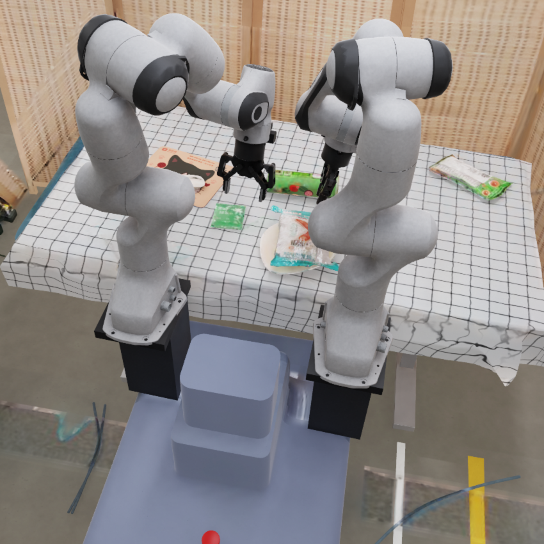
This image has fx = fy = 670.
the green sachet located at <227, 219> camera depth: 185 centimeters
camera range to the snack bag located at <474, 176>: 197 centimeters
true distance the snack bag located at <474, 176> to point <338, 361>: 83 centimeters
